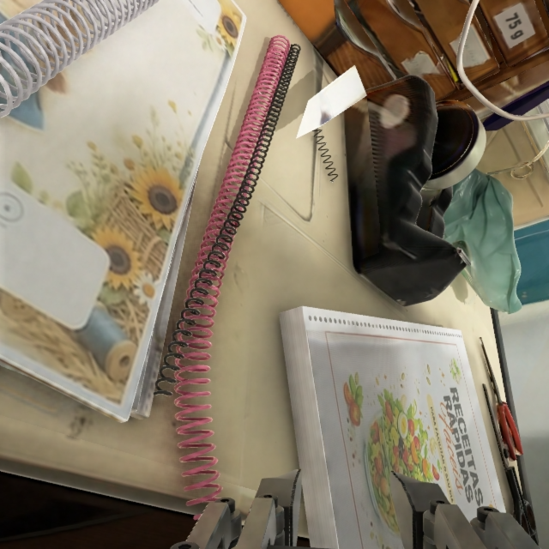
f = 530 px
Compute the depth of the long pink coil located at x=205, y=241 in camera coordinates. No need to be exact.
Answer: Maybe 28 cm.
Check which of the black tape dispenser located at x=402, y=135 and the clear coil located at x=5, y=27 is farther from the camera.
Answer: The black tape dispenser is further.
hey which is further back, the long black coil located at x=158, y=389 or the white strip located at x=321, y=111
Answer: That's the white strip.
